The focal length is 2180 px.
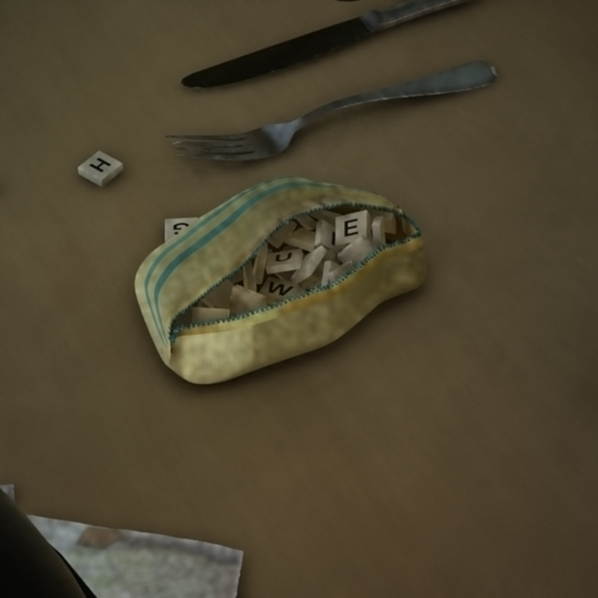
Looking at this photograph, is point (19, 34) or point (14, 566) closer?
point (14, 566)

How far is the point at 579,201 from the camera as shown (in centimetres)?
124.4

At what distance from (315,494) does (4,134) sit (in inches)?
13.20

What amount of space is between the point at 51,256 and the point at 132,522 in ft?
0.653

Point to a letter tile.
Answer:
[294, 256]

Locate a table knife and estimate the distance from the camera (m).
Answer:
(335, 37), 1.346 m

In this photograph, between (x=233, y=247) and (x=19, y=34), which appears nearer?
(x=233, y=247)

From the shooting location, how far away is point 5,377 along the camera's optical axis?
116.1 centimetres

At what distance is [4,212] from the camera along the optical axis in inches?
49.24

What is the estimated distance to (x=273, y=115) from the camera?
130.3cm

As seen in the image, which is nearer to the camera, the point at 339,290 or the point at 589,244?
the point at 339,290

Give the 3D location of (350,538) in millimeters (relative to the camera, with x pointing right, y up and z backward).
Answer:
(25, -119, -1079)

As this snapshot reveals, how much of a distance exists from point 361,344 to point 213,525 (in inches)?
5.64

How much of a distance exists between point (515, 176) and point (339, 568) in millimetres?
300

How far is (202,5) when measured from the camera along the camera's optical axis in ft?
4.527

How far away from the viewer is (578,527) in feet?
3.542

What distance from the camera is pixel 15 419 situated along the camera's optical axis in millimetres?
1140

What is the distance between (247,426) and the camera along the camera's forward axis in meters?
1.132

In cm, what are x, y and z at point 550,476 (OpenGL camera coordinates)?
(12.7, -9.0, -110.3)

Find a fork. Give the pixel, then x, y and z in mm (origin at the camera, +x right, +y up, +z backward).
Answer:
(280, 137), at (-11, 95, -1282)
